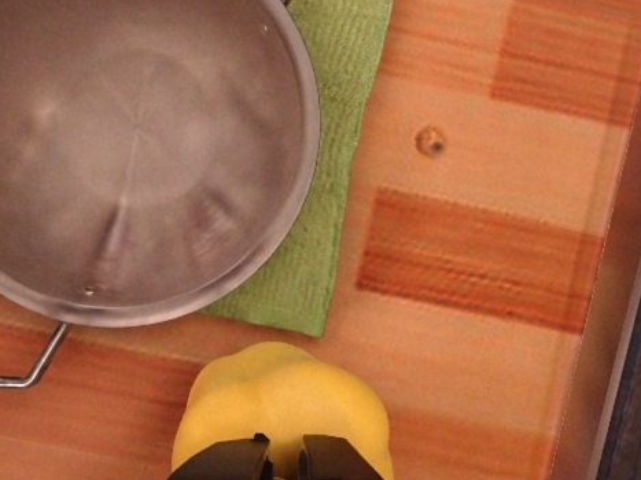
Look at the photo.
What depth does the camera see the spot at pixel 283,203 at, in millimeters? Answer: 198
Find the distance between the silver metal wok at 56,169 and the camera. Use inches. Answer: 8.8
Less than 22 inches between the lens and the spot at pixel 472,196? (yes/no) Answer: Yes
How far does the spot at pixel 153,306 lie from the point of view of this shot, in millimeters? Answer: 199
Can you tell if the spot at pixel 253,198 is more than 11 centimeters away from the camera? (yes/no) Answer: Yes
